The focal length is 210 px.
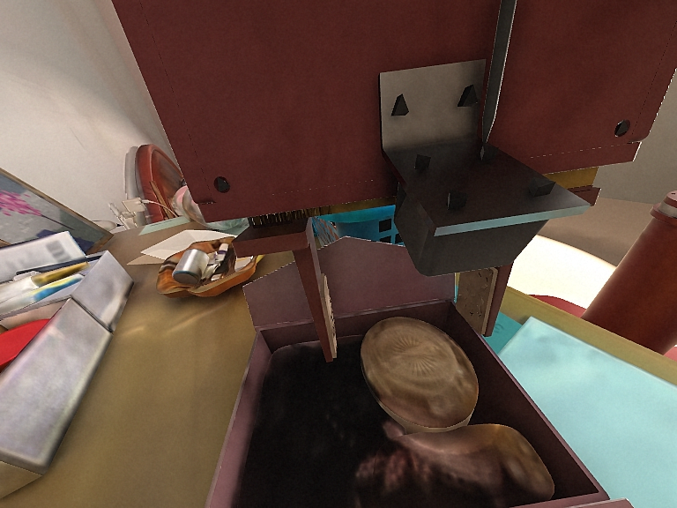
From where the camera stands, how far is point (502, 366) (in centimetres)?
10.6

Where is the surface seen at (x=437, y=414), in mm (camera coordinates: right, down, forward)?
(47, 76, 98)

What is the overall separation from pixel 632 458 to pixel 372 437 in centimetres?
14.8

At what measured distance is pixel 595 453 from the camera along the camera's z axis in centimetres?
11.6

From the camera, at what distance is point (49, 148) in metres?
0.62

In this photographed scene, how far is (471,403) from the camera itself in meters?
0.10

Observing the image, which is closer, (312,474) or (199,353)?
(312,474)

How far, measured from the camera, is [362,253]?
137 mm

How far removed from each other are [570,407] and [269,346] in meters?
0.21

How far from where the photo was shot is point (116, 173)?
0.99 meters

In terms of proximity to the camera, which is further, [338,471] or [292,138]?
[338,471]

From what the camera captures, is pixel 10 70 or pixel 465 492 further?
pixel 10 70

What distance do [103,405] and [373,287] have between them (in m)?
0.25

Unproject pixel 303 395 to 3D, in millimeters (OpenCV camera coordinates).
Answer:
(-20, 81, 118)

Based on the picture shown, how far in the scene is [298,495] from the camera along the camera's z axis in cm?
8.7

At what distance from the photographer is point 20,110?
570 millimetres

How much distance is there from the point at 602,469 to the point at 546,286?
1.50m
